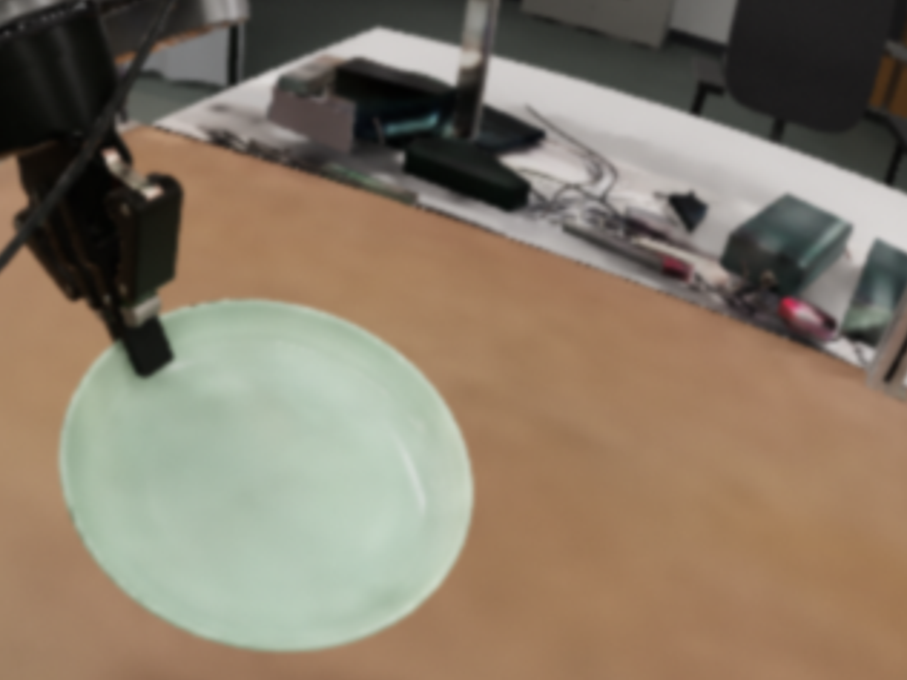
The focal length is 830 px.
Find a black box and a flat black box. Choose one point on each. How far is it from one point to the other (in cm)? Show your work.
Black box: pixel (469, 170), depth ≈ 110.9 cm
Flat black box: pixel (406, 90), depth ≈ 117.0 cm
Difference across the image ≈ 15.5 cm
Depth difference = 117.0 − 110.9 = 6.1 cm
Straight-line distance = √(difference across the image² + depth difference²) = √(15.5² + 6.1²) = 16.7 cm
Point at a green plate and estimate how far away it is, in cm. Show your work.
Position in the image: (222, 515)
Edge pixels: (60, 474), (470, 474)
Apparent size = 470 − 60 = 410 px
Physical size ≈ 19.4 cm
Distance = focal length × physical size / apparent size = 830 × 19.4 / 410 = 39.3 cm
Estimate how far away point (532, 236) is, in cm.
105.2
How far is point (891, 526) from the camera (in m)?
0.68
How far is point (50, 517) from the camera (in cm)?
61.0
